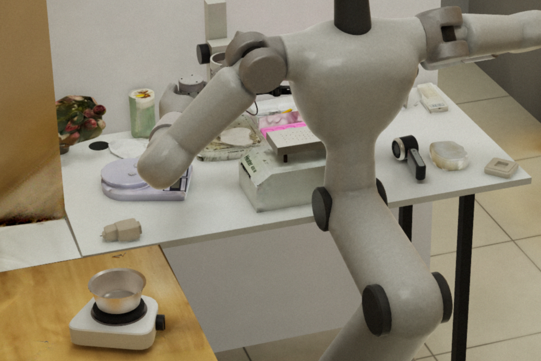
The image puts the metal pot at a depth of three hundred five centimetres.
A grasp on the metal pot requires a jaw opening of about eleven centimetres.
